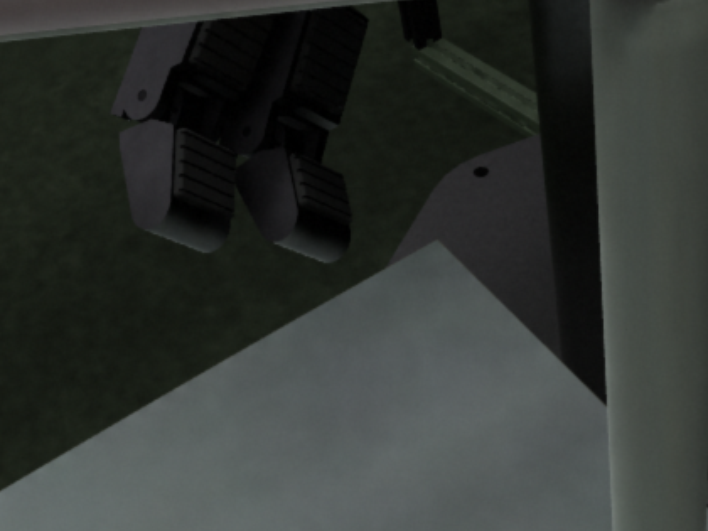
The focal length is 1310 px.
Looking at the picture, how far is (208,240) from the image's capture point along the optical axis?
1.051 feet

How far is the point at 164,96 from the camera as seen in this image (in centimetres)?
31.7

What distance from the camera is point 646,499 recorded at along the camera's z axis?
11.44 inches

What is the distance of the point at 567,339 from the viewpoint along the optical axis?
0.806m

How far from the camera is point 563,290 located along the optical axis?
0.773 m

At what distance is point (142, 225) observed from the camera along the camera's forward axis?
31.0 cm

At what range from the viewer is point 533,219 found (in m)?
1.041

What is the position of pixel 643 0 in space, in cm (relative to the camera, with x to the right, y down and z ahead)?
(4.2, -3.9, 19.4)

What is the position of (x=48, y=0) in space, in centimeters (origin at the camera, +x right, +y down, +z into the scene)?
(-3.0, -2.6, 12.9)

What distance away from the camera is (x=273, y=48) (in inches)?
13.43

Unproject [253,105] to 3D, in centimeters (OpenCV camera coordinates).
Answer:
(-2.6, -4.2, 34.1)

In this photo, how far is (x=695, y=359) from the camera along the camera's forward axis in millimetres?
256

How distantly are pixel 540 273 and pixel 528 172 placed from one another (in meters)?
0.112
